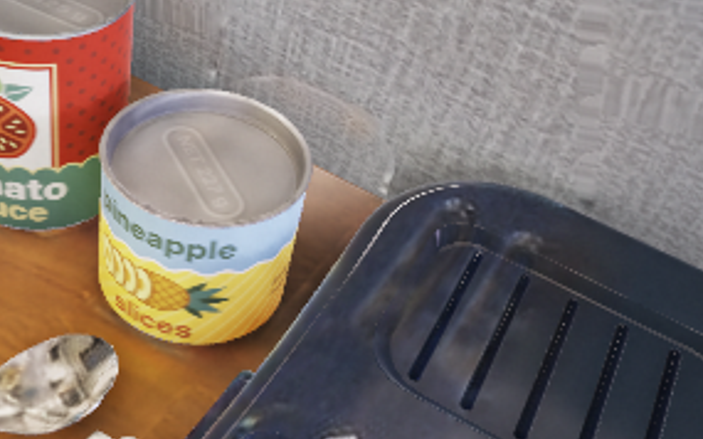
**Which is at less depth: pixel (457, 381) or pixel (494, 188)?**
pixel (457, 381)

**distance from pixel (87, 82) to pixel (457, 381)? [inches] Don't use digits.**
six inches

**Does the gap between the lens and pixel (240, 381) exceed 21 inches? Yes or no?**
no

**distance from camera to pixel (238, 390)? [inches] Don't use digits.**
ten inches

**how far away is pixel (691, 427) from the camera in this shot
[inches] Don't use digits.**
eleven inches

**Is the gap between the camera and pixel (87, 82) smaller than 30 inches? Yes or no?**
yes

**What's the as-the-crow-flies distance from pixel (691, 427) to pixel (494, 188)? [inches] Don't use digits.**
four inches

